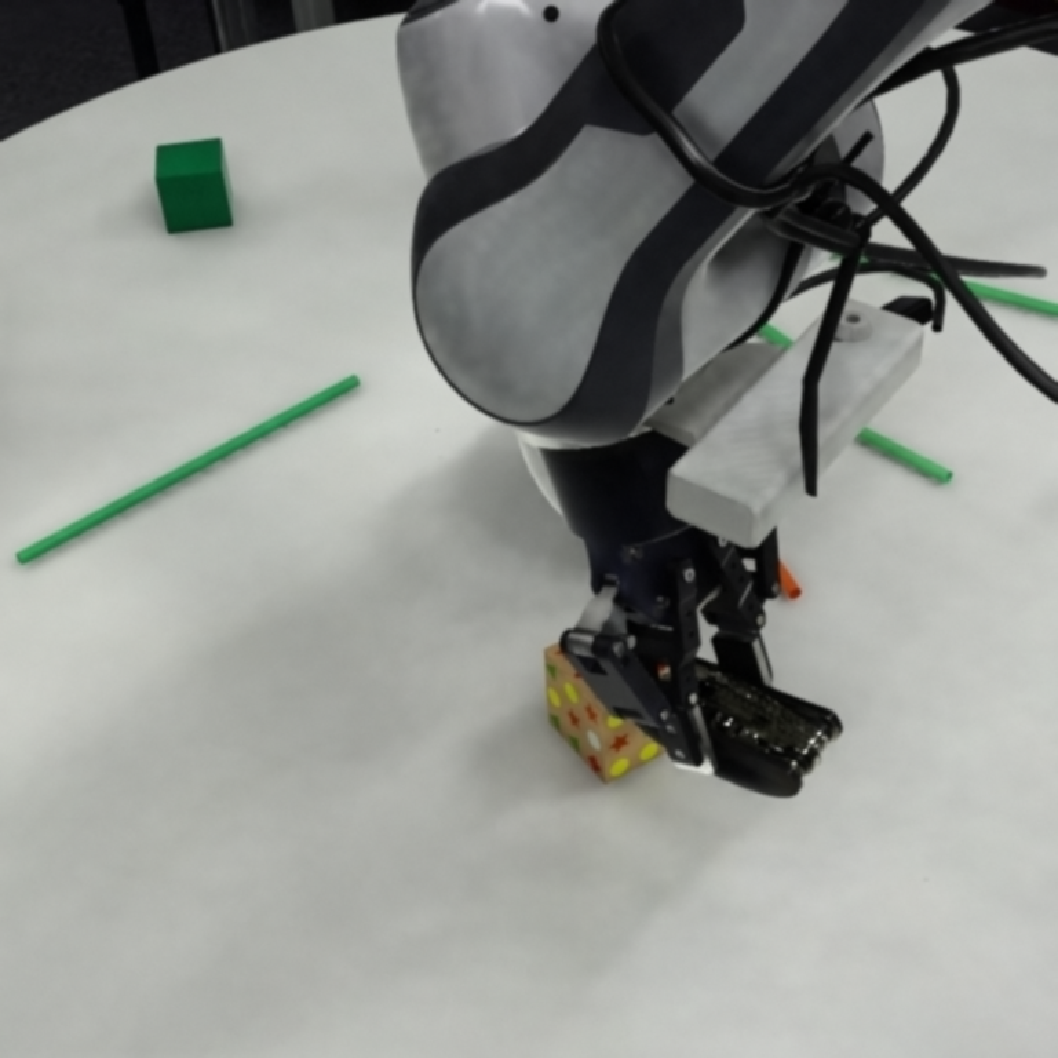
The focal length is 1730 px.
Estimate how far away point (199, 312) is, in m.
1.217
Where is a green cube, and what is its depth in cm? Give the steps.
Location: (181, 166)
Opposite edges: (188, 142), (199, 230)
Size in pixels = sqrt((199 - 188)^2 + (230 - 142)^2) = 89 px
Actual size: about 6.6 cm
Depth = focal length * actual size / size in pixels = 1730 * 6.6 / 89 = 128.3 cm
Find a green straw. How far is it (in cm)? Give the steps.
Location: (215, 453)
Opposite edges: (18, 559), (359, 379)
Size in pixels = sqrt((359 - 18)^2 + (559 - 379)^2) = 386 px
Actual size: about 24.8 cm
Depth = focal length * actual size / size in pixels = 1730 * 24.8 / 386 = 111.2 cm
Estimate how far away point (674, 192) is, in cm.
46.9
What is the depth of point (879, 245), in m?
0.571
